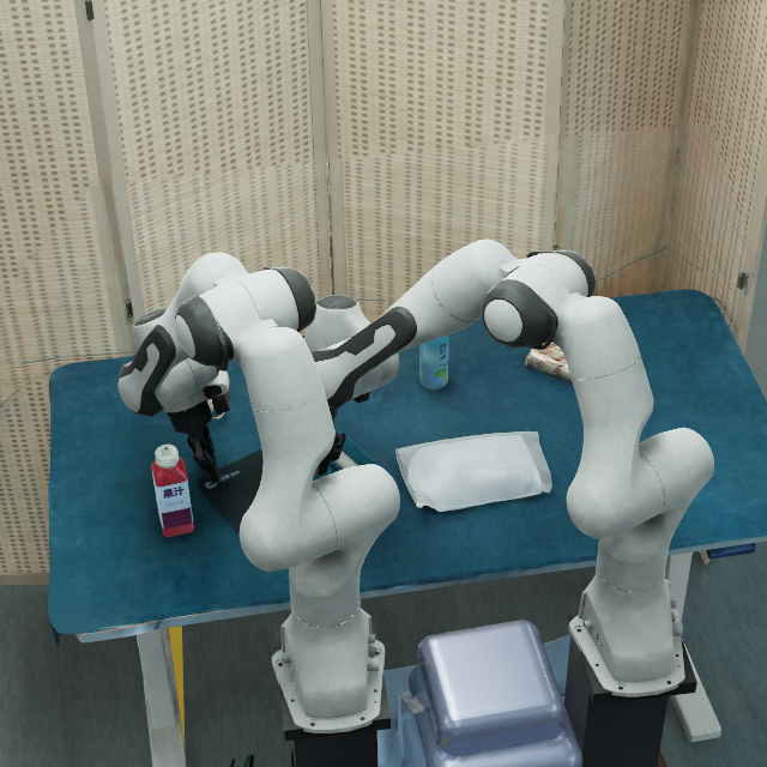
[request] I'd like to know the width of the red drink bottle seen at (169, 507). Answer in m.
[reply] Roughly 0.06 meters
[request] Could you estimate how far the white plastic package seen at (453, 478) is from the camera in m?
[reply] Roughly 2.94 meters
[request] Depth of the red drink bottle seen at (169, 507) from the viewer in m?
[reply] Roughly 2.86 meters
